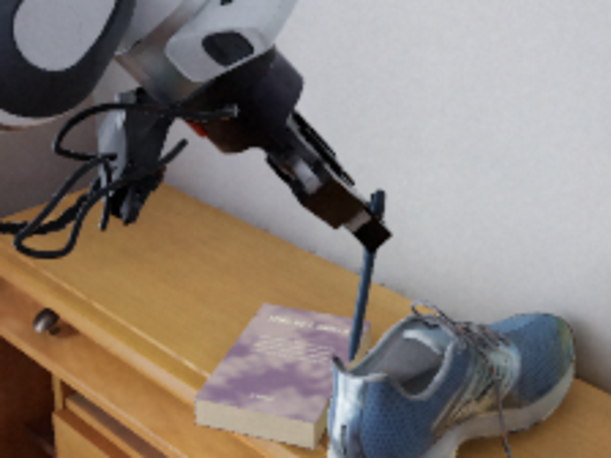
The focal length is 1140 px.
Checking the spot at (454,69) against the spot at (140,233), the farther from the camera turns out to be the spot at (140,233).
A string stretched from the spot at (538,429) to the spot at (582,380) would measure 3.9 inches.
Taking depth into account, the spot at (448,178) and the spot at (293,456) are 12.0 inches apart.
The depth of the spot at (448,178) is 42.1 inches.
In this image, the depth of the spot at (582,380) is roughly 40.5 inches.
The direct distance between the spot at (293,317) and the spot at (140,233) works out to 11.4 inches.
